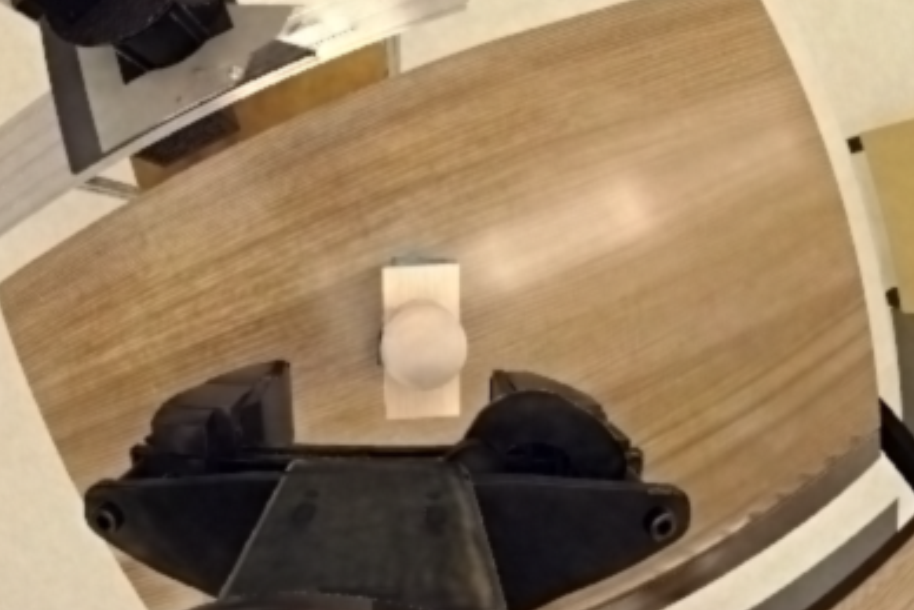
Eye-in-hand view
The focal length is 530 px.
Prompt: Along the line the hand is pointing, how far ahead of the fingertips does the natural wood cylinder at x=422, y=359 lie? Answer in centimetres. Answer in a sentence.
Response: For the fingertips to be even with the natural wood cylinder at x=422, y=359, the arm must advance 3.3 centimetres.

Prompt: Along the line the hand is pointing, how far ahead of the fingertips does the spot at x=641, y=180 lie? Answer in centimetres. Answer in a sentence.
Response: For the fingertips to be even with the spot at x=641, y=180, the arm must advance 18.5 centimetres.

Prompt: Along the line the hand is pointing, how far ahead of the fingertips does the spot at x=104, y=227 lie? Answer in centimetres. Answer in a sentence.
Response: For the fingertips to be even with the spot at x=104, y=227, the arm must advance 18.4 centimetres.

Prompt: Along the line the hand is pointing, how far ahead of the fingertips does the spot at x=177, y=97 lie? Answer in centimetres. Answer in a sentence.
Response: For the fingertips to be even with the spot at x=177, y=97, the arm must advance 18.4 centimetres.

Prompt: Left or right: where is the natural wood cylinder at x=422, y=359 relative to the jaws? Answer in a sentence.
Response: Relative to the end effector, the natural wood cylinder at x=422, y=359 falls on the right.

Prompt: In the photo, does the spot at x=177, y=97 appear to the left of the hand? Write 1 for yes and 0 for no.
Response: 1

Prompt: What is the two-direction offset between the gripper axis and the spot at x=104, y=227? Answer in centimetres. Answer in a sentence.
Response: To center the spot at x=104, y=227 on the tool axis, the gripper moves 20.0 centimetres left and 6.1 centimetres up.

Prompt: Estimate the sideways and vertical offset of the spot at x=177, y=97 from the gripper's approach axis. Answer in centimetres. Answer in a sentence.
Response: The alignment correction needed for the spot at x=177, y=97 in the end effector's frame is 14.6 centimetres left and 14.6 centimetres up.

